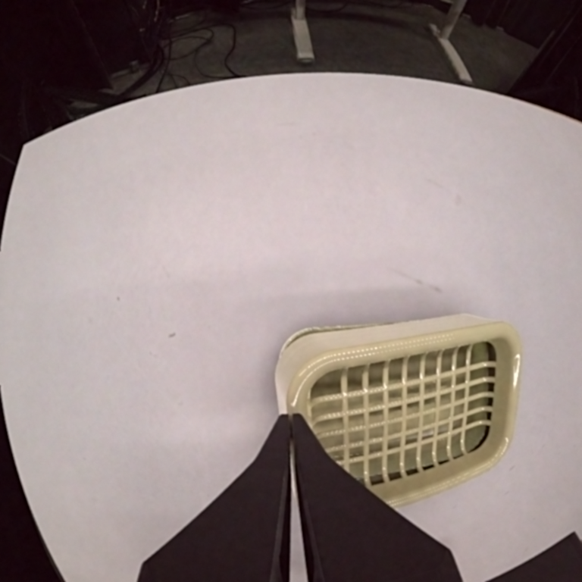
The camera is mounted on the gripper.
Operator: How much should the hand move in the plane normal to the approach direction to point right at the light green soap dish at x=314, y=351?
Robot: right by 9 mm, up by 21 mm
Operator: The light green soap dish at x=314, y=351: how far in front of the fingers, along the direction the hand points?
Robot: approximately 19 mm
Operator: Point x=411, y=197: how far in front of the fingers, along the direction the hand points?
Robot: approximately 108 mm
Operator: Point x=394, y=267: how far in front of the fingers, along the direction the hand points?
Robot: approximately 87 mm
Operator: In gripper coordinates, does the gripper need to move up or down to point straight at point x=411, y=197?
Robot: up
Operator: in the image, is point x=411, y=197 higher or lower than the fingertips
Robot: higher
